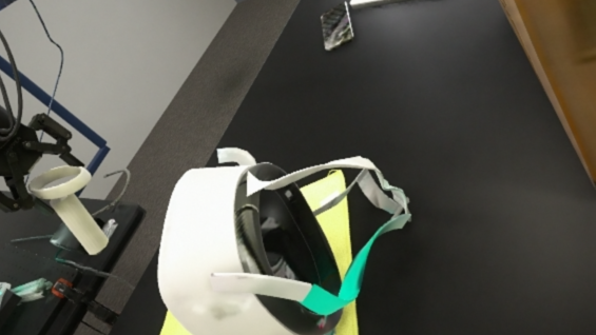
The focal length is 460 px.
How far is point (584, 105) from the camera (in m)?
0.35
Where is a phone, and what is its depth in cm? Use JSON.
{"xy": [332, 26], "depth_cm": 95.4}
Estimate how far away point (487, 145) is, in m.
0.54
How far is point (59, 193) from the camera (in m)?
0.66
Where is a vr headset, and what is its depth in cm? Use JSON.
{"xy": [268, 247], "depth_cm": 54.3}
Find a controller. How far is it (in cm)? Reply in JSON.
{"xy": [76, 219], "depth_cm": 70.2}
